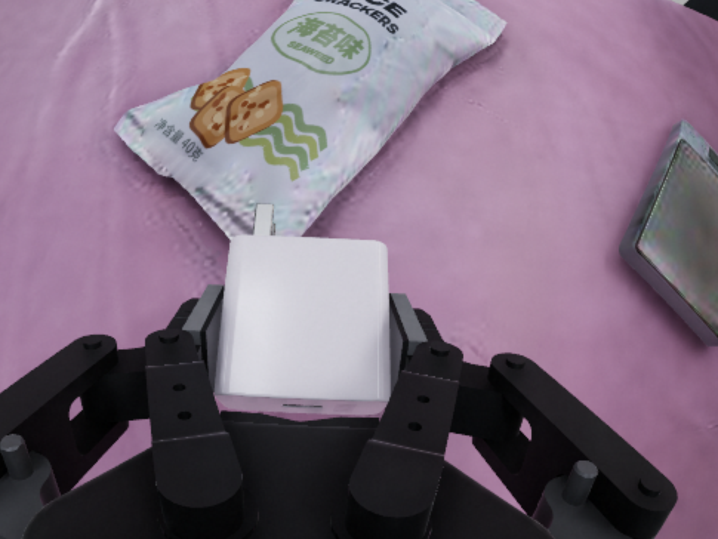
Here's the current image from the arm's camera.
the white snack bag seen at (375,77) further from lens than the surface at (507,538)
Yes.
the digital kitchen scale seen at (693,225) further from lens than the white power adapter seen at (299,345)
Yes.
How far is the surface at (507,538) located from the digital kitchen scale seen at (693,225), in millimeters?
274 mm.
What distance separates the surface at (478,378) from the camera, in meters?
0.115 m.
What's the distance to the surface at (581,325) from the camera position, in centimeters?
25.3 cm.
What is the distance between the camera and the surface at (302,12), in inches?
9.1 in.
